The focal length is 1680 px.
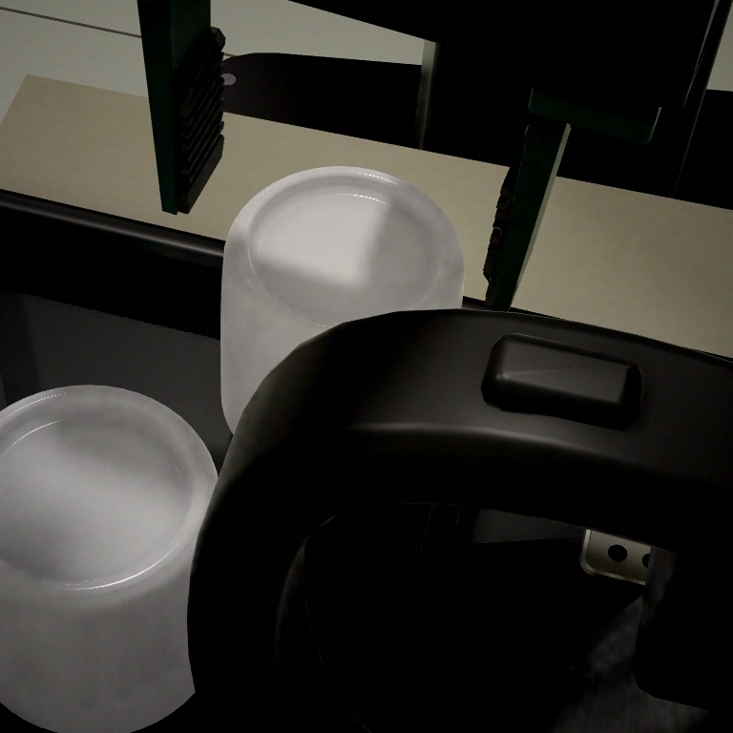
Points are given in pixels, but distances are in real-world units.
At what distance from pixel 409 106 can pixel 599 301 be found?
2.162 ft

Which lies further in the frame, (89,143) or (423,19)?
(89,143)

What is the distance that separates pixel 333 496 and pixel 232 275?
0.20m

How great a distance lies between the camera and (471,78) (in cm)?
84.2

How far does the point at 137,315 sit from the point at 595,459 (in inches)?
12.91

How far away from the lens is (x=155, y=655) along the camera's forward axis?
39.8cm

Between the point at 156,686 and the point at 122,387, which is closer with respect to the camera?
the point at 156,686

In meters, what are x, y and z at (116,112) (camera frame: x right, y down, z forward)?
(-0.088, -0.090, 0.593)

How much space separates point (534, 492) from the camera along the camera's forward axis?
0.754 feet

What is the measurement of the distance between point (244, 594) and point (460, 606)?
7.36 inches

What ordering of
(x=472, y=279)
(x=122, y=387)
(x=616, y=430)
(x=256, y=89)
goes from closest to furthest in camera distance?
(x=616, y=430), (x=122, y=387), (x=472, y=279), (x=256, y=89)

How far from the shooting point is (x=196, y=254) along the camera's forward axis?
1.697ft

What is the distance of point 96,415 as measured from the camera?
0.41 meters

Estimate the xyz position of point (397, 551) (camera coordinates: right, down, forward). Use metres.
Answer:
(0.008, 0.050, 0.459)

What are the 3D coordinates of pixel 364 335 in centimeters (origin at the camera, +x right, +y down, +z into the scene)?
(0.0, -0.5, 24.8)

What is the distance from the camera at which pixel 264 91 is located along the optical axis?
119.1 centimetres

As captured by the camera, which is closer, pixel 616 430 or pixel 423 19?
pixel 616 430

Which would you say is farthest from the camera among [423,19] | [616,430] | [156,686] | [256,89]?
[256,89]

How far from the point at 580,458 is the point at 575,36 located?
5.38 inches

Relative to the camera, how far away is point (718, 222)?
0.58m

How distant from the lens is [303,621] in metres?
0.32

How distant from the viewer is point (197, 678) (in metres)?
0.30

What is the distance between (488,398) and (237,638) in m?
0.08
